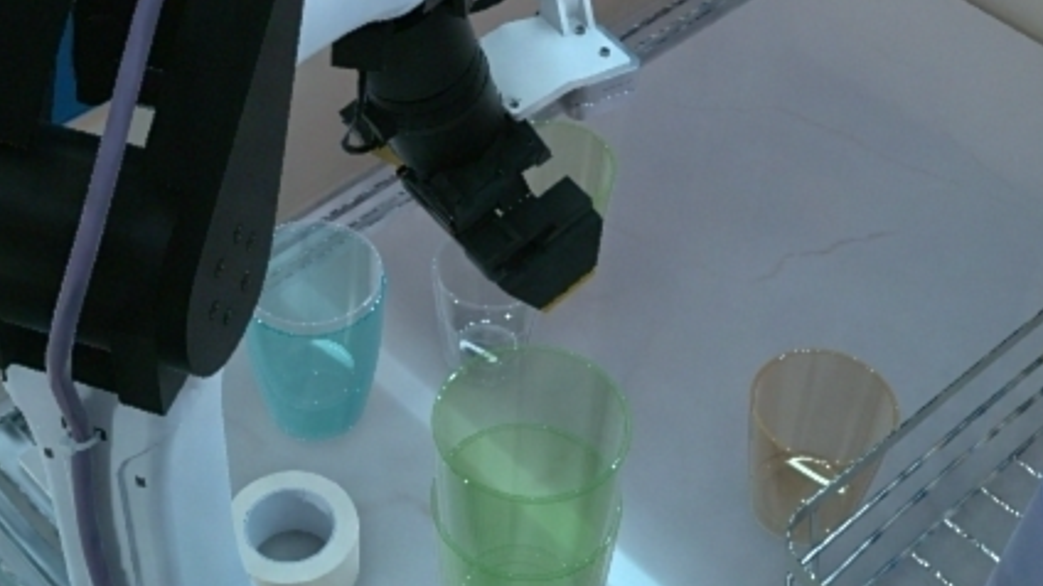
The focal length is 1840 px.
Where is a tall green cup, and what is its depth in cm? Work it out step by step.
Pixel: (507, 471)
Endpoints: (531, 345), (531, 573)
Size in the image = 573 - 345 = 228 px
Real size ~ 9.5 cm
Distance = focal length * real size / size in the image = 1840 * 9.5 / 228 = 76.7 cm
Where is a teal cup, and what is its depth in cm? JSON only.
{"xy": [330, 385], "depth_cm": 94.6}
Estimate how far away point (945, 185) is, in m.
1.154
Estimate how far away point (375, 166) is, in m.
1.207
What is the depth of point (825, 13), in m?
1.279
